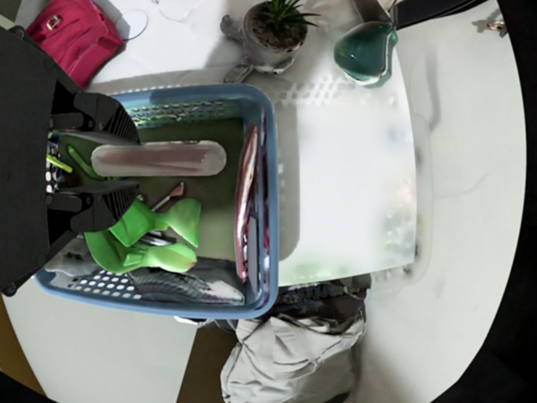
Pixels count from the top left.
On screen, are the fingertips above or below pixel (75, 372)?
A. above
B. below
A.
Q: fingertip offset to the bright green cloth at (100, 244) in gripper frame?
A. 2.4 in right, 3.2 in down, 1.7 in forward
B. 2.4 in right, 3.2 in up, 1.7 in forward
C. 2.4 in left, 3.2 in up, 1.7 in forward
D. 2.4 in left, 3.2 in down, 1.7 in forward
D.
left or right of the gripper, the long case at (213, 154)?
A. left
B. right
B.
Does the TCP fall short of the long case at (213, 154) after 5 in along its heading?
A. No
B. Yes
A.
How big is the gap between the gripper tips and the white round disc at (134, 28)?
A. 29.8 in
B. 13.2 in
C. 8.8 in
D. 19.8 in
C.
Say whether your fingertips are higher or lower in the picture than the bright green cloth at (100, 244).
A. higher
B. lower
A.
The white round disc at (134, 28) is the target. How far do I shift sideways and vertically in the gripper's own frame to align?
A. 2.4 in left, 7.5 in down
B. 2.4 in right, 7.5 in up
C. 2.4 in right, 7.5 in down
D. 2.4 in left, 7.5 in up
D.
